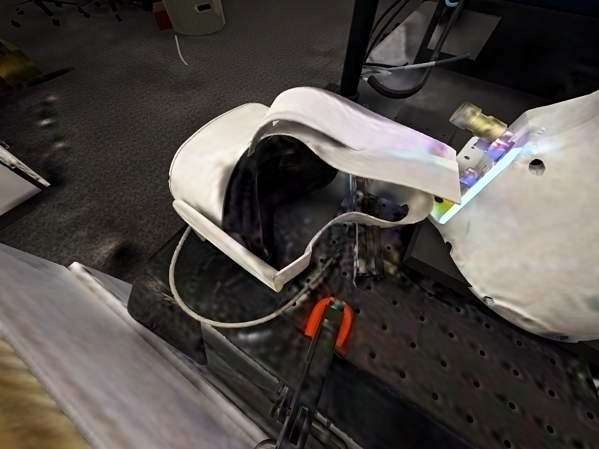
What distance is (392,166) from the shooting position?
0.139 m

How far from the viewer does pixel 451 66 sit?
42.0cm

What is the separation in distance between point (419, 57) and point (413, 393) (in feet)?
1.868

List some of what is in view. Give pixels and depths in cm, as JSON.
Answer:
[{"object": "headset", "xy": [225, 178], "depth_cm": 17.6}]

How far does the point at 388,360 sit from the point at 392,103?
401mm

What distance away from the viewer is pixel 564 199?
115 millimetres

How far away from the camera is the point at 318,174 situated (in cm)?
25.4

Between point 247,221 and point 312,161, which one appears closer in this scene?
point 247,221

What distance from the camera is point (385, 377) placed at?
0.168 metres

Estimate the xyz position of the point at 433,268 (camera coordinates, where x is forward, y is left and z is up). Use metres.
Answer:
(0.175, -0.110, -0.036)

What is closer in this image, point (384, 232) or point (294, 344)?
point (294, 344)

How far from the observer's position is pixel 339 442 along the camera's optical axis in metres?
0.263

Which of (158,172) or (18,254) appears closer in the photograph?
(18,254)

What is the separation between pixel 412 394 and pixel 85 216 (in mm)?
1533

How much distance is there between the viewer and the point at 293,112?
14.2cm

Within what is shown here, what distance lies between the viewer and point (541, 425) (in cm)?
15.6

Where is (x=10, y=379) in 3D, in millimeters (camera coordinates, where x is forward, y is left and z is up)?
(102, 139, -74)

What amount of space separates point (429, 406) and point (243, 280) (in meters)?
0.182
